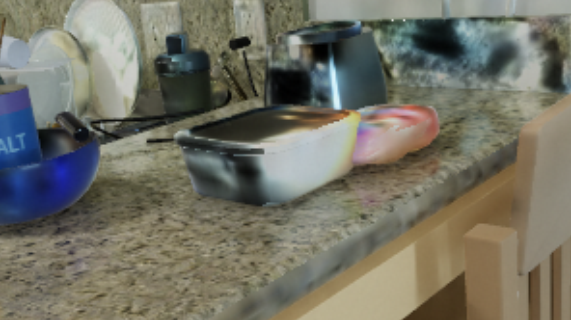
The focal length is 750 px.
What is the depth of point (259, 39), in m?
1.347
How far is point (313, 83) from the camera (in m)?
0.992
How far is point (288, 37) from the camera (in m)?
1.006
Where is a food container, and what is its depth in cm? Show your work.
Location: (313, 137)
Opposite edges: (191, 178), (356, 131)
Size in the image = sqrt((356 - 191)^2 + (178 - 131)^2) = 172 px
Physical size: about 17.0 cm
Distance from the camera = focal length * physical size / size in the image = 750 * 17.0 / 172 = 74.1 cm
